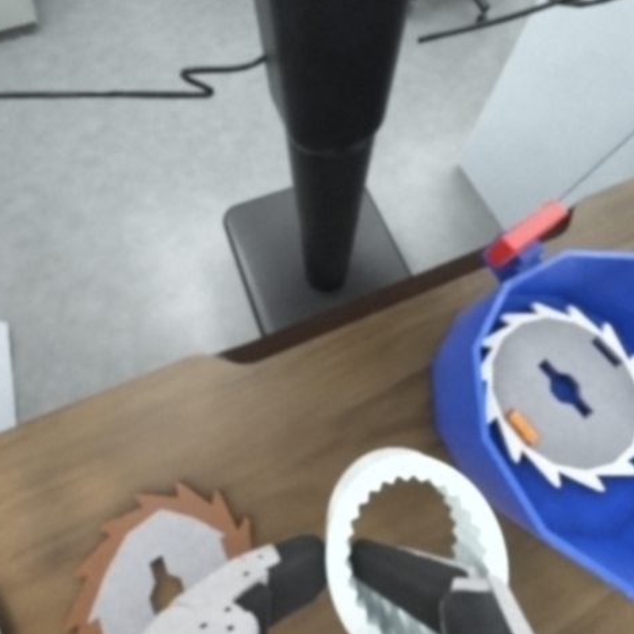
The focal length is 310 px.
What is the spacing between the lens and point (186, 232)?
1.17 metres

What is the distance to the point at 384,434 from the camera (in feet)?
0.82

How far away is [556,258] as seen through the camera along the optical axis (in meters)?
0.19

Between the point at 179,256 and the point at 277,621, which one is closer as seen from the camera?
the point at 277,621

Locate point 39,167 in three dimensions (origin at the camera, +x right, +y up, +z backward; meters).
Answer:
(-1.098, 0.620, -1.270)

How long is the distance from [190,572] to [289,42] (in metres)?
0.40

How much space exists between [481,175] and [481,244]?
0.26 metres

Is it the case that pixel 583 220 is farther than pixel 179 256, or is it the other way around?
pixel 179 256

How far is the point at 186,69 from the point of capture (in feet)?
0.93

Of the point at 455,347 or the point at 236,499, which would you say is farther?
the point at 236,499

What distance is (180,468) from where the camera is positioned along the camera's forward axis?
252 mm

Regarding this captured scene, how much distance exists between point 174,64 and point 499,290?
1843mm

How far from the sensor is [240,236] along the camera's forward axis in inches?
35.60

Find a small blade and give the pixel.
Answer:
[622, 394]

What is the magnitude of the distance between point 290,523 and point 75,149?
1.66 meters

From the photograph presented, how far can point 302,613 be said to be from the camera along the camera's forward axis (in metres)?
0.23

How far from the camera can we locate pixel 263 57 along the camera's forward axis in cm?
30.5

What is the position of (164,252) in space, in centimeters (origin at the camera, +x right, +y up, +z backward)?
(-54.1, 25.1, -114.9)
